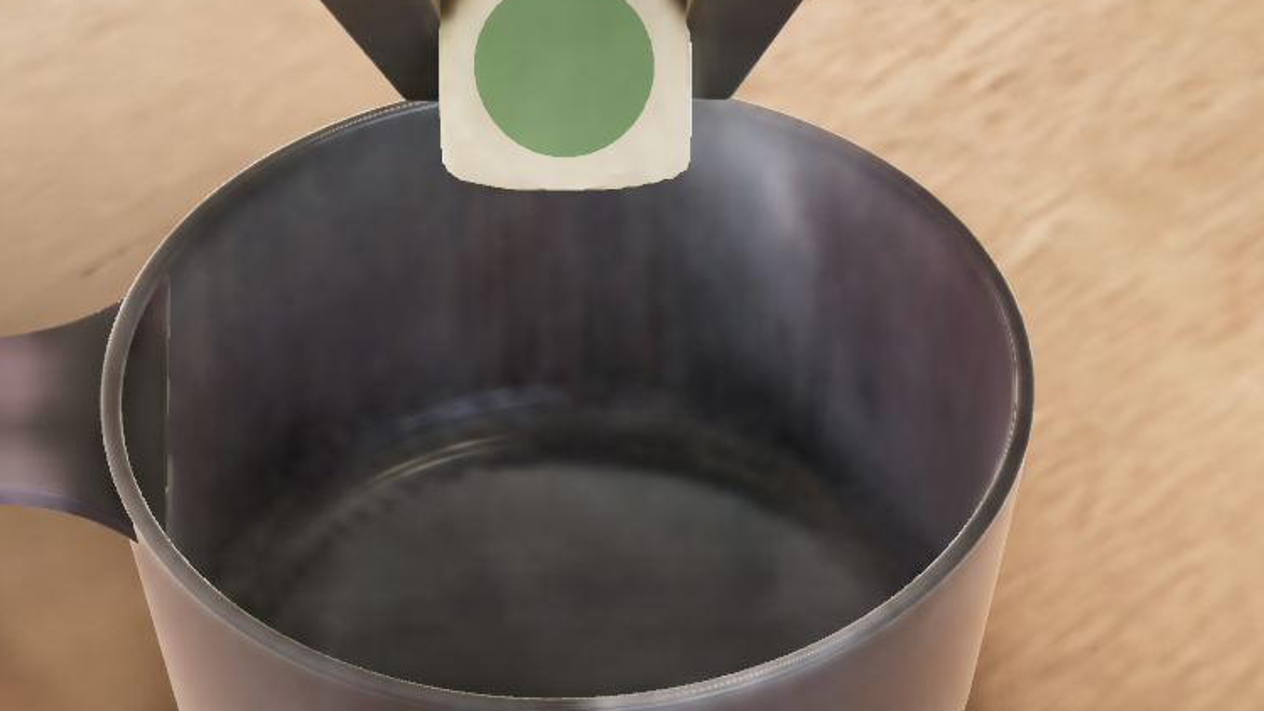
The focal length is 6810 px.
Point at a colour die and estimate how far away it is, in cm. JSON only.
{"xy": [539, 24], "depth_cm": 56.3}
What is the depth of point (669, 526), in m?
0.65
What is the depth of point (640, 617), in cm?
64.2
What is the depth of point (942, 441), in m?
0.63
